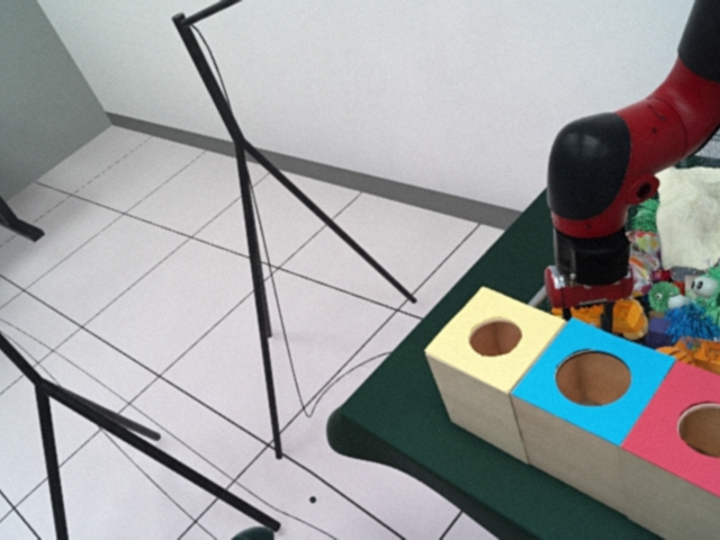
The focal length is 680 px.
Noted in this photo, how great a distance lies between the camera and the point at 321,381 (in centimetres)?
214.0

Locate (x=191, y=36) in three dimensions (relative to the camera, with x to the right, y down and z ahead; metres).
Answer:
(-0.352, -0.488, 1.413)

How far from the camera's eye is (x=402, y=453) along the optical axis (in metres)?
0.968

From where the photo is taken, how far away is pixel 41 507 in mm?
2114

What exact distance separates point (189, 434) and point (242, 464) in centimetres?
25.4

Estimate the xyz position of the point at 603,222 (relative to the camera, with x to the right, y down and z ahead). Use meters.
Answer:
(0.274, -0.054, 0.780)

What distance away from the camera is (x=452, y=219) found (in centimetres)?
254.2

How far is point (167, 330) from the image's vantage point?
259.8 cm

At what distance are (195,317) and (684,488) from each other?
2.147 m

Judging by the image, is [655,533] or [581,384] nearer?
[655,533]

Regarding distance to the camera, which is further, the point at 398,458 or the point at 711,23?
the point at 398,458

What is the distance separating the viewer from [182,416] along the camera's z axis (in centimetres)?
221.8

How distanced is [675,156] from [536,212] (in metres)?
0.479

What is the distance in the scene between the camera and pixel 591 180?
2.447ft

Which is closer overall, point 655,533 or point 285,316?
point 655,533

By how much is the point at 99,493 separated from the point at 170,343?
61.7cm

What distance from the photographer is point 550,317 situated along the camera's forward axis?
859mm
